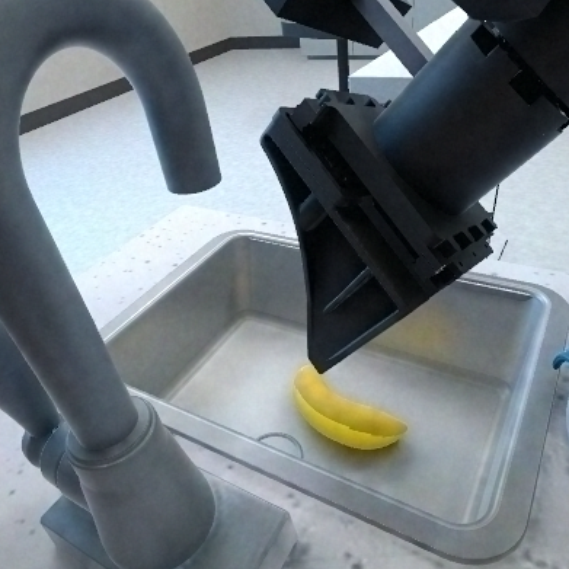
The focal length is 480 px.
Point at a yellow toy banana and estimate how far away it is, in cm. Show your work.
Pixel: (358, 432)
Endpoints: (292, 384), (388, 443)
Apparent size = √((388 - 292)² + (443 - 384)²) = 113 px
True size ≈ 7.2 cm
Distance = focal length × true size / apparent size = 480 × 7.2 / 113 = 30.6 cm
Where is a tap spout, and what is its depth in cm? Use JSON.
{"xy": [19, 258], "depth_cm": 10.5}
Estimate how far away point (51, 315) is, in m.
0.115
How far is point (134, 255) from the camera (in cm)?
38.8
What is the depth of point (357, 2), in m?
0.201
